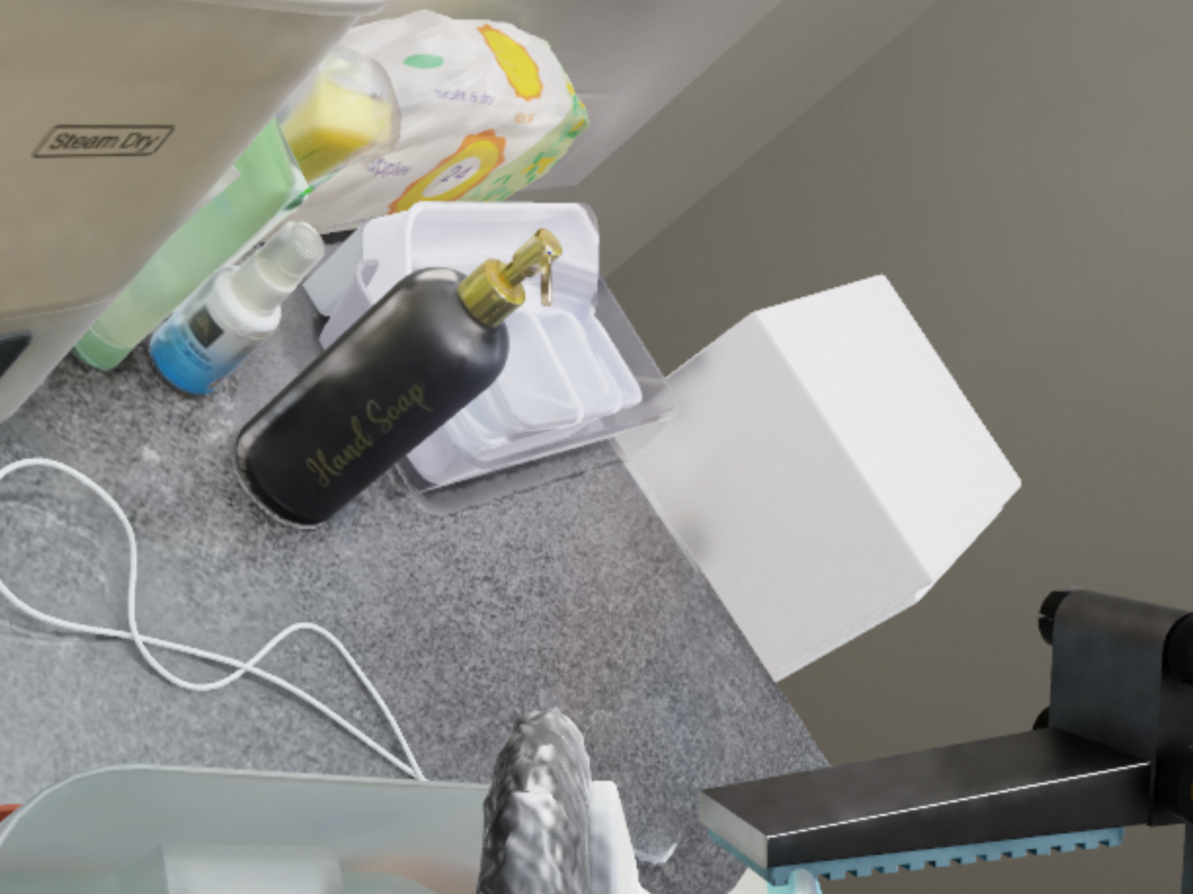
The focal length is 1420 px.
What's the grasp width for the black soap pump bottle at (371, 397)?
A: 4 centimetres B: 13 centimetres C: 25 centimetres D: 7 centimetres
D: 7 centimetres

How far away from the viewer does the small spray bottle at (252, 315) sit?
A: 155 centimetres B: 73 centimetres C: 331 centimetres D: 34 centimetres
B: 73 centimetres

